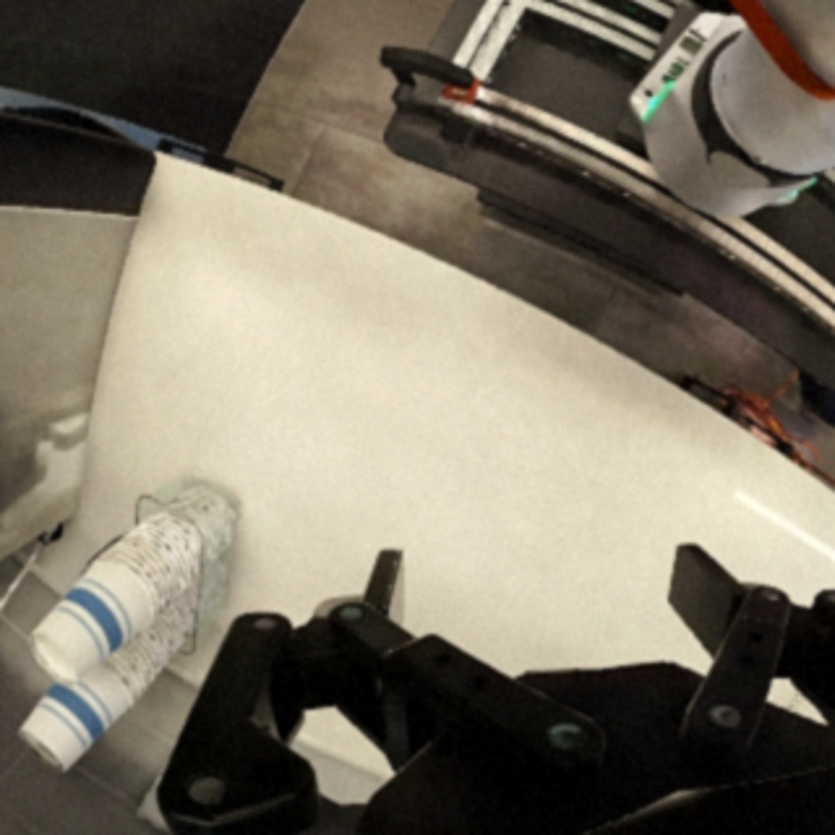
The left/right gap between the gripper fingers and the spot at [87, 643] measures 13.5 inches to the left.
Judging by the wrist camera, the tool tip reaches alignment with the spot at [87, 643] by moving down.
Straight-line range from the fingertips to the spot at [377, 504]: 17.3 inches.
